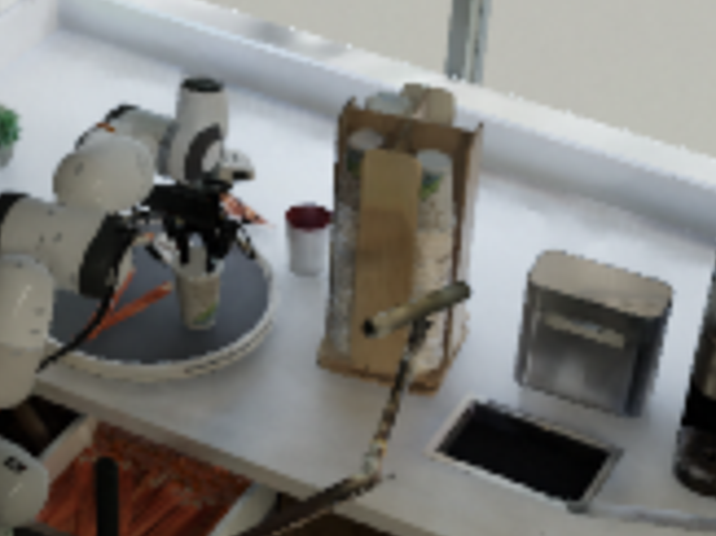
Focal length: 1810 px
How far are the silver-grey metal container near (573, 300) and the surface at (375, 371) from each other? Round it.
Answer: 0.4 m
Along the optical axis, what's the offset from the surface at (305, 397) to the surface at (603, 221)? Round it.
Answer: 0.5 m
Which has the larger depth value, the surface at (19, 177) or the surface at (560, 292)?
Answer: The surface at (19, 177)
